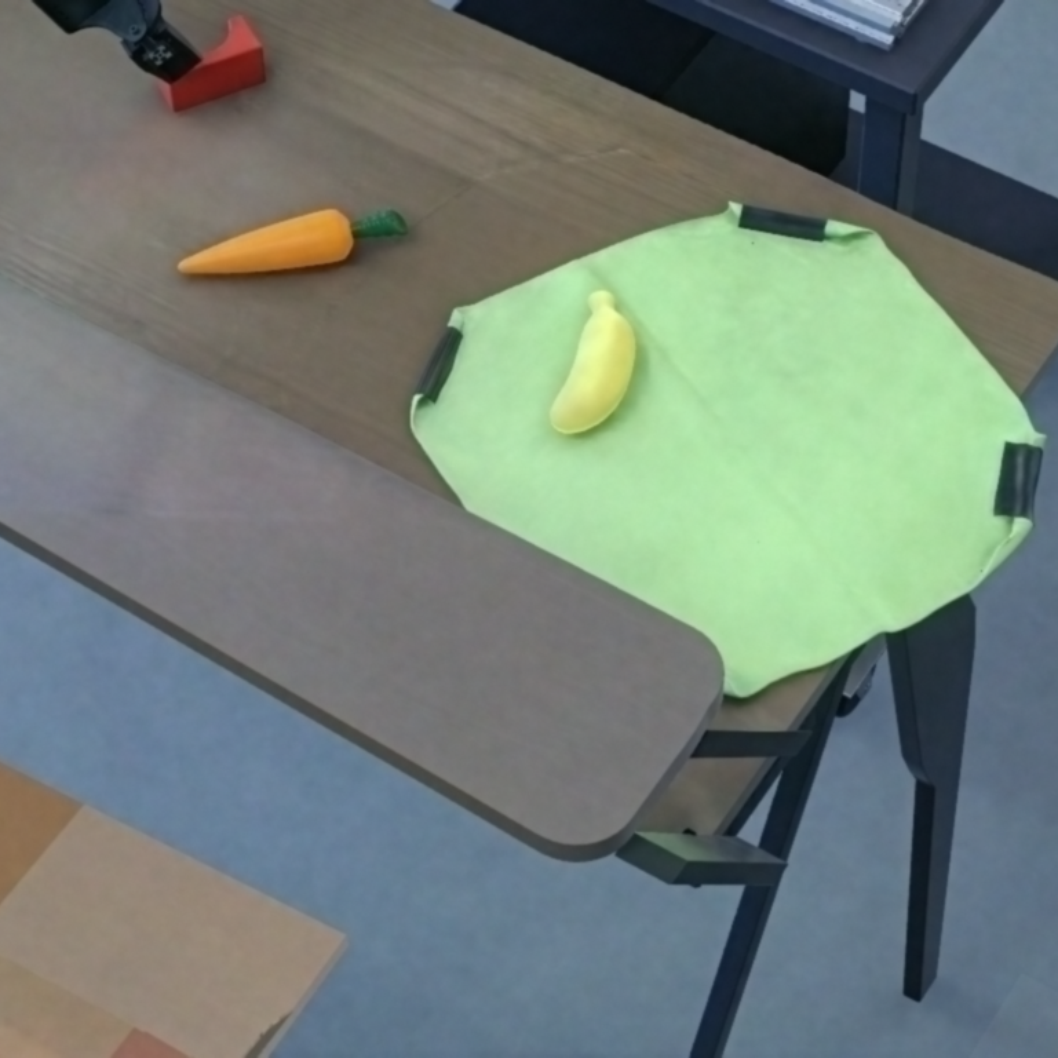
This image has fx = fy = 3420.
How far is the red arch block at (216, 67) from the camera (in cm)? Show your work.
True size ≈ 6.4 cm
Edge pixels: (165, 97), (260, 43)
Size in the image = √((260 − 165)² + (97 − 43)²) = 109 px
Depth = focal length × true size ÷ size in the image = 3420 × 6.4 ÷ 109 = 200.8 cm
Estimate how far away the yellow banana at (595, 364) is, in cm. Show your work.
True size ≈ 3.1 cm
Edge pixels: (576, 358), (630, 377)
Size in the image = √((630 − 576)² + (377 − 358)²) = 57 px
Depth = focal length × true size ÷ size in the image = 3420 × 3.1 ÷ 57 = 186.0 cm
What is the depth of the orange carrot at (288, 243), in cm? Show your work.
True size ≈ 12.9 cm
Edge pixels: (177, 266), (404, 221)
Size in the image = √((404 − 177)² + (266 − 221)²) = 231 px
Depth = focal length × true size ÷ size in the image = 3420 × 12.9 ÷ 231 = 191.0 cm
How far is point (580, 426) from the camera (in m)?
1.828
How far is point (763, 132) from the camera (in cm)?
254.8
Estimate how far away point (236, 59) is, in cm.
198.0
